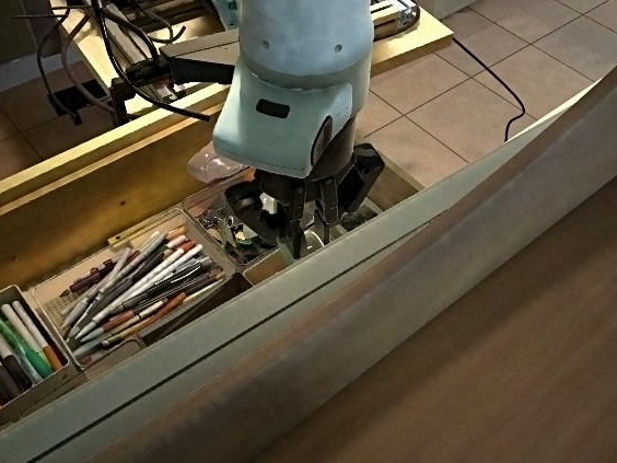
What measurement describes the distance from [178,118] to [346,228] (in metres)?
0.283

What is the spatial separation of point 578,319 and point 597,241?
4.8 centimetres

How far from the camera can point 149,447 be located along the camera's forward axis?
0.207 m

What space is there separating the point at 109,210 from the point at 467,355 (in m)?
0.750

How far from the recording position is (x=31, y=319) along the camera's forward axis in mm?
870

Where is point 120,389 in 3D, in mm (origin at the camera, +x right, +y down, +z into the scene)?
(-75, 63, 261)

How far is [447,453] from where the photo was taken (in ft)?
0.789

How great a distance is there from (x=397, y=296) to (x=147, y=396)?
0.351 feet

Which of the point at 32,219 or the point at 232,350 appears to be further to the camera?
the point at 32,219

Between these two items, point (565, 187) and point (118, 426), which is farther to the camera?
point (565, 187)

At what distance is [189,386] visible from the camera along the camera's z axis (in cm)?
26.2

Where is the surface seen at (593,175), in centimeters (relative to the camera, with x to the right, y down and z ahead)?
(14.3, -2.8, 31.9)

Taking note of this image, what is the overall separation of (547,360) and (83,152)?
724mm

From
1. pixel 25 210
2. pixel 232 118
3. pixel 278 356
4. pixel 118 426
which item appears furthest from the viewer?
pixel 25 210

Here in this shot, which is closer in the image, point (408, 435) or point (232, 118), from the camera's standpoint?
point (408, 435)

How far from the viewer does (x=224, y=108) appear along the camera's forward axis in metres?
0.409

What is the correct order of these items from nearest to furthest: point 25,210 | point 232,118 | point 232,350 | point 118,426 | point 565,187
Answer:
point 118,426, point 232,350, point 565,187, point 232,118, point 25,210

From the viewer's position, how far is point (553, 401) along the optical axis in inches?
10.00

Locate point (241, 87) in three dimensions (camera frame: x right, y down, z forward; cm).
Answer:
(-4.2, -9.1, 41.4)

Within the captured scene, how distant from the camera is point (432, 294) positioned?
271 mm

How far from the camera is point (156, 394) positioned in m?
0.260

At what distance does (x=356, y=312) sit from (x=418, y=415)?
0.048 m

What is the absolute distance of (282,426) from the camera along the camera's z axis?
0.243 meters
